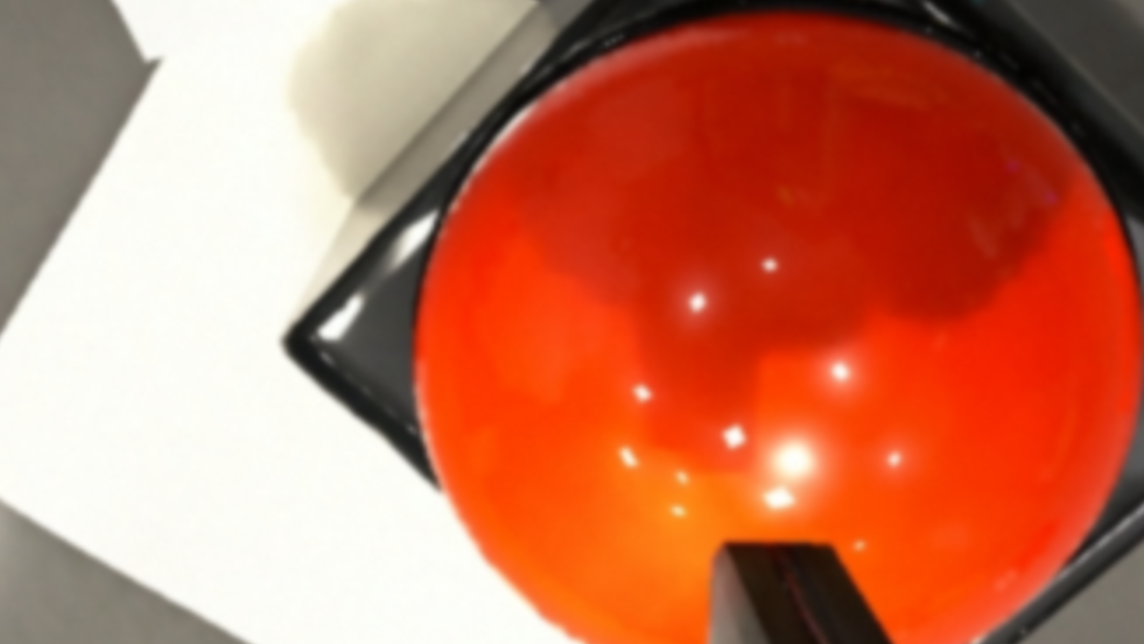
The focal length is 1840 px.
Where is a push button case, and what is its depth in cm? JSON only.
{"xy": [795, 330], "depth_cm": 20.2}
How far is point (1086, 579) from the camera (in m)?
0.248
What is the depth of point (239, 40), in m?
0.312
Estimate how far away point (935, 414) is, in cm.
20.4
